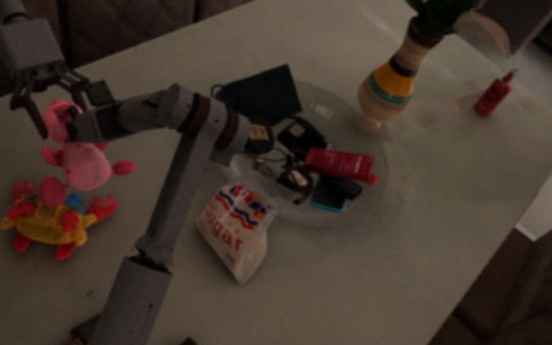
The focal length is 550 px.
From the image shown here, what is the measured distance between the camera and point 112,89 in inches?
46.23

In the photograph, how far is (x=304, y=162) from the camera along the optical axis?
1186 millimetres

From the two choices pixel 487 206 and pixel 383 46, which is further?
pixel 383 46

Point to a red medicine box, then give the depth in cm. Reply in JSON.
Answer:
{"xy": [324, 161], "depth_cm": 115.0}

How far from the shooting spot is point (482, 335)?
5.056 ft

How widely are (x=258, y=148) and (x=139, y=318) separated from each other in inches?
24.54

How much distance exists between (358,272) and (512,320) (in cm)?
63.7

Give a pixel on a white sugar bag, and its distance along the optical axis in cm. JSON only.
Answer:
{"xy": [252, 205], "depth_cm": 95.2}

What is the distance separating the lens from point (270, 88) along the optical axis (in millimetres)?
1202

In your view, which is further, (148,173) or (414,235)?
(414,235)

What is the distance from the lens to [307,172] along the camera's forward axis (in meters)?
1.133

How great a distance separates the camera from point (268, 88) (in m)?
1.199

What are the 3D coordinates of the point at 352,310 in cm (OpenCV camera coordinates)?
(14.2, 25.6, 103.2)

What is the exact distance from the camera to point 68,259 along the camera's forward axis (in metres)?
0.921

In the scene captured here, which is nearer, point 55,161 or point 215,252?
point 55,161

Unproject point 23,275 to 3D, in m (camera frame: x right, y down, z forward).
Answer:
(-0.409, 0.167, 0.881)

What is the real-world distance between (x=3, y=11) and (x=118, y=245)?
1.434ft

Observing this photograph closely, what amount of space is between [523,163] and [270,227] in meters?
0.769

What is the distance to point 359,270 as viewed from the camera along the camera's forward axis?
109.1cm
